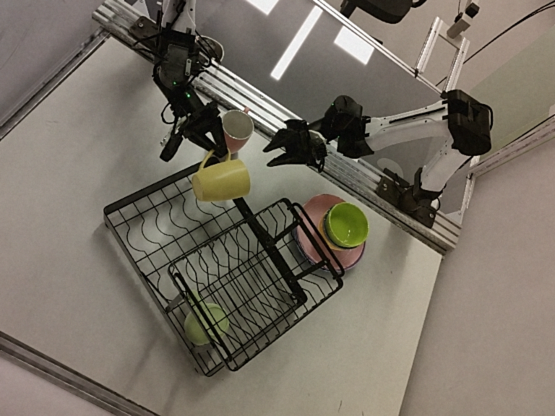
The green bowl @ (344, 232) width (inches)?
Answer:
Around 4.4in across.
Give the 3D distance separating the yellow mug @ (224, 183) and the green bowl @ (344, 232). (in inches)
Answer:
~14.5in
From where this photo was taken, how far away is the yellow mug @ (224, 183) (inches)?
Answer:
About 32.7in.
